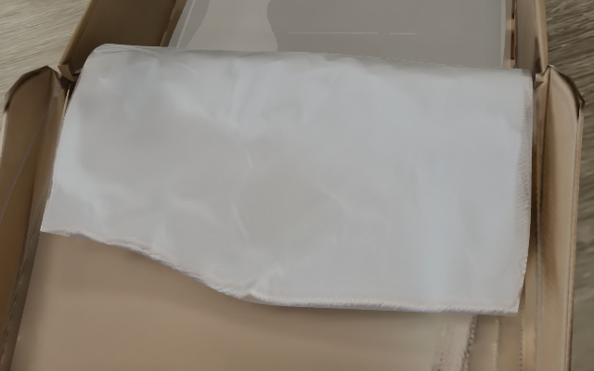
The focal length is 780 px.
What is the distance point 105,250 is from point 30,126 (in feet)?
0.304

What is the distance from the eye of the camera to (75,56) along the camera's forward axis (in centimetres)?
52.7

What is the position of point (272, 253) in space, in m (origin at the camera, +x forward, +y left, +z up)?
(0.447, 0.014, -0.039)

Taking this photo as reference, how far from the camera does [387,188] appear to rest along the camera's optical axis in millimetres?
441

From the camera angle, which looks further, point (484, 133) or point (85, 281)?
point (85, 281)

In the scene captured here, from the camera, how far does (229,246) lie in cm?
45.1

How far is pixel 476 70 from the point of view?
1.535ft

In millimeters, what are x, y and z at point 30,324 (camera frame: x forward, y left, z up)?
(491, 167, -87)

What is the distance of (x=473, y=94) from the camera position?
1.499 feet

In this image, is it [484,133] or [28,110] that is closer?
[484,133]

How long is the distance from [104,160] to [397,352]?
0.206 m

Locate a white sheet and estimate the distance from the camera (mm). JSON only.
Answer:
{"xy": [318, 144], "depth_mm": 462}

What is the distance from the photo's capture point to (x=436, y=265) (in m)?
0.420

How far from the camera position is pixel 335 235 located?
1.442 ft

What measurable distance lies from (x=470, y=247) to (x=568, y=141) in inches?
3.06

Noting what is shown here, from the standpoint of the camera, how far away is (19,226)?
488mm

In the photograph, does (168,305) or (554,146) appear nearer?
(554,146)

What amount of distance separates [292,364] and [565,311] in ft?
0.508
